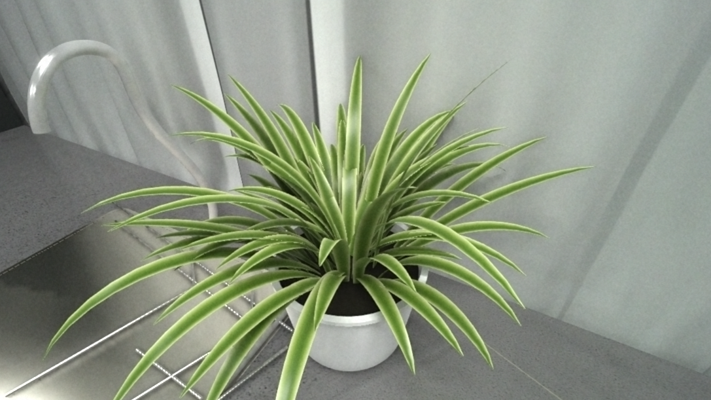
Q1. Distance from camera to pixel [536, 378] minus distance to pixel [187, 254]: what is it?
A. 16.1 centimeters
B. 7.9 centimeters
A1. A

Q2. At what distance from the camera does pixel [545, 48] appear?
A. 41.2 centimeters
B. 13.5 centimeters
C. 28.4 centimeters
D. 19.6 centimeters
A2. A

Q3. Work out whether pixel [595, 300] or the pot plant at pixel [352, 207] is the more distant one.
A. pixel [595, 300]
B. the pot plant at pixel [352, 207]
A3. A

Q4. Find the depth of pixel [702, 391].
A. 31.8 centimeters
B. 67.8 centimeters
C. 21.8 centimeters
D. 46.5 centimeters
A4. D

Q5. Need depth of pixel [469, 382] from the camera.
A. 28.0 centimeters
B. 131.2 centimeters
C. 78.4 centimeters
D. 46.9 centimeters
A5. D

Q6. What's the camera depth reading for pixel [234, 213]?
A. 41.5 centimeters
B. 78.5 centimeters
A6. B

